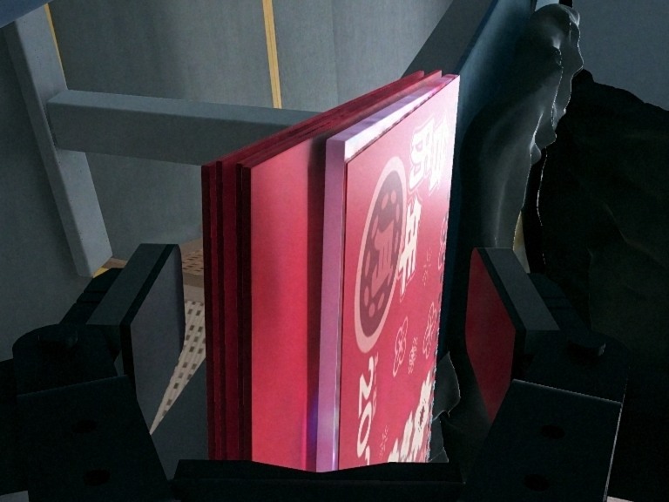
**Question:** Depth reading at the red spiral calendar at (317, 236)? (Unit: centimetres) Tell me briefly.
**Answer:** Close to 18 cm.

**Question:** More than 10 cm between the camera and the spot at pixel (388, 342)? Yes or no?
**Answer:** yes

**Question:** Between the red spiral calendar at (317, 236) and the spot at pixel (388, 342), what's the distance? (Unit: centimetres) Tell me briefly.
**Answer:** Around 6 cm.

**Question:** So how far away from us is the spot at pixel (92, 373) in this picture? (Unit: centimetres) Tell me briefly.
**Answer:** Approximately 10 cm.

